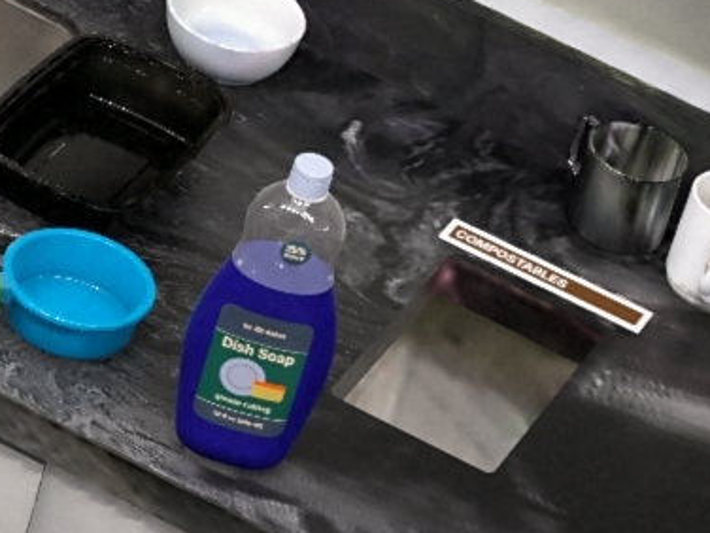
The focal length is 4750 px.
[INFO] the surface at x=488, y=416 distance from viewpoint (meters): 4.05
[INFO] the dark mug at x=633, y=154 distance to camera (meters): 3.94
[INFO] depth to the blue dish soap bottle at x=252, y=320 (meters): 3.47
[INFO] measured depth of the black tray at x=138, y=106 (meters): 3.88
